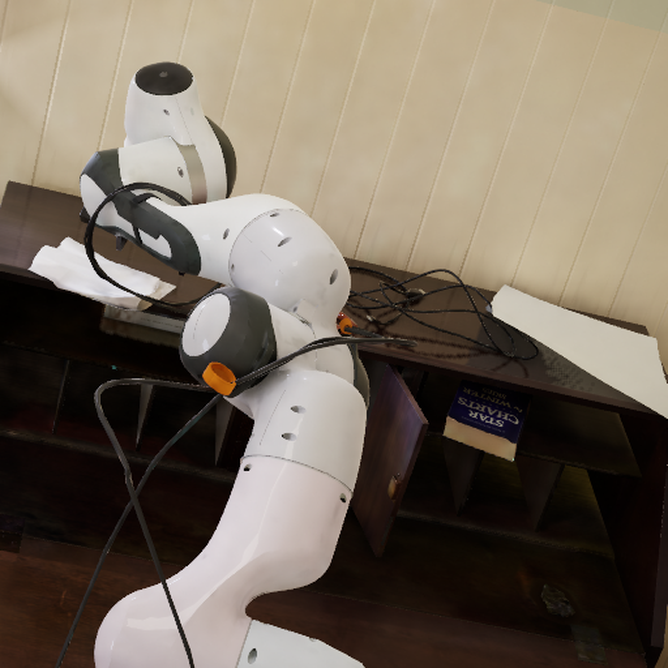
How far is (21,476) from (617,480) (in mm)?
899

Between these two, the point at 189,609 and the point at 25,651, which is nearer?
the point at 189,609

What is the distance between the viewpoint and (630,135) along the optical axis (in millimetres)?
2547

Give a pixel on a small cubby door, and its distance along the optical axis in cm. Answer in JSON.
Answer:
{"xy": [390, 433], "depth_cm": 235.4}

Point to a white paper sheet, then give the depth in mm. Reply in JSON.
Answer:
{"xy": [611, 356], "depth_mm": 2535}

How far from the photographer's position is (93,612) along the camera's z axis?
6.922ft

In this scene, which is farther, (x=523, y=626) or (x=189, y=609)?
(x=523, y=626)

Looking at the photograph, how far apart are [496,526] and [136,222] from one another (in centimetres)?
87.1

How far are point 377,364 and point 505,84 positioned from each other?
452 mm

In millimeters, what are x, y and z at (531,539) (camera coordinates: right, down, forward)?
(291, 303, 2518)

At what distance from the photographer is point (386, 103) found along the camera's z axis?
250.2cm

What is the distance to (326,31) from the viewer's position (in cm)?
244.4

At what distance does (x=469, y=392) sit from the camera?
8.248 ft

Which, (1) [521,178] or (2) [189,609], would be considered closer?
(2) [189,609]

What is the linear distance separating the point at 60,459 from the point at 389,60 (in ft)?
2.421

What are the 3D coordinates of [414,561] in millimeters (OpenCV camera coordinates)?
(112, 318, 2390)

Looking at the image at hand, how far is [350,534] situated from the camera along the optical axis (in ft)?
7.893

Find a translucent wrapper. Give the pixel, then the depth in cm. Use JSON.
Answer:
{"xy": [565, 608], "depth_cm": 238.5}

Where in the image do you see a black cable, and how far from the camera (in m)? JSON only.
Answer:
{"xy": [410, 294], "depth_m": 2.515}

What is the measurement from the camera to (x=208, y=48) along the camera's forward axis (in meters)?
2.447

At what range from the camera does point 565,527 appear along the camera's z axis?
2.570 m
